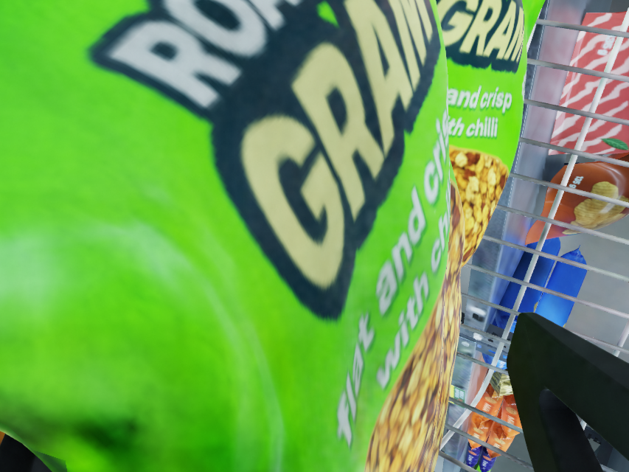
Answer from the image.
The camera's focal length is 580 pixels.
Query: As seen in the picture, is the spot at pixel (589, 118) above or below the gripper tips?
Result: above
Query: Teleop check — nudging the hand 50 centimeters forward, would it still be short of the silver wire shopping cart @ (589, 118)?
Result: no
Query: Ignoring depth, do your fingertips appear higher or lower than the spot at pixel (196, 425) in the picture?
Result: higher
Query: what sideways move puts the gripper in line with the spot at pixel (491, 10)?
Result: right: 8.6 centimeters
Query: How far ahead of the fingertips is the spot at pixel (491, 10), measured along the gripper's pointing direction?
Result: 16.6 centimeters
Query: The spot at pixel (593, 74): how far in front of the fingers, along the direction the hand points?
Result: 24.3 centimeters
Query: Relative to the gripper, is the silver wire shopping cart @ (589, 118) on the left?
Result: no
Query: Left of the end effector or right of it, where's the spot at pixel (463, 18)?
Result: right
